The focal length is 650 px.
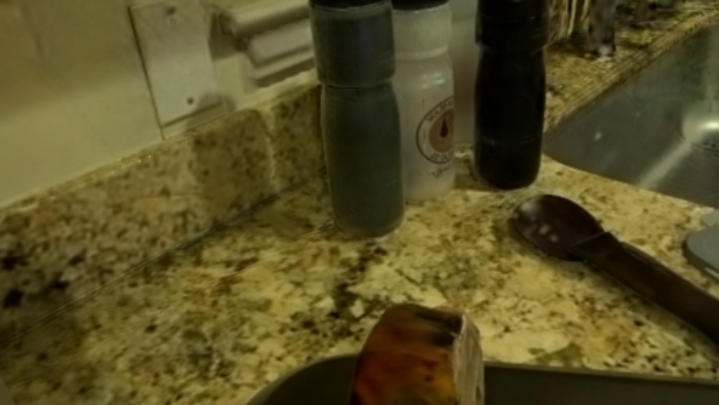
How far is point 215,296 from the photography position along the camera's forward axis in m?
0.565

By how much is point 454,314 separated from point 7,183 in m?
0.522

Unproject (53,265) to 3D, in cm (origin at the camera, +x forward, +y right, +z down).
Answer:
(55.3, -25.5, 5.3)

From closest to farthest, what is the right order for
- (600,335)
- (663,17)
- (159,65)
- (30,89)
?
(600,335) → (30,89) → (159,65) → (663,17)

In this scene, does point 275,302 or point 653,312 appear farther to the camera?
point 275,302

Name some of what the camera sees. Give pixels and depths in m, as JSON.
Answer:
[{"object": "grey water bottle", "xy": [360, 176], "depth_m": 0.582}, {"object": "dark brown spoon", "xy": [562, 229], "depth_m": 0.593}, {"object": "black bottle", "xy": [494, 99], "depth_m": 0.626}]

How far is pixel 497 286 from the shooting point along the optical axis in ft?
1.778

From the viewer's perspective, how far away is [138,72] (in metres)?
0.579

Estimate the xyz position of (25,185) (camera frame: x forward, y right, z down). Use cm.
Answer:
(53.7, -27.1, -1.4)

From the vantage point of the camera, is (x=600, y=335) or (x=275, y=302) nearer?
(x=600, y=335)

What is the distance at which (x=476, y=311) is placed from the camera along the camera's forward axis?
20.39 inches

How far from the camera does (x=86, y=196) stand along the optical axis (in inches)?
21.87

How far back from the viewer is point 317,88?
71.2 cm

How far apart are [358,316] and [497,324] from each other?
0.365 ft

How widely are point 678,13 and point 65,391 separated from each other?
3.865 ft

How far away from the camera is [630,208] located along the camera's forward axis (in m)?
0.628

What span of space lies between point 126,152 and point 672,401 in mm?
521

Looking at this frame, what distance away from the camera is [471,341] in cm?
11.0
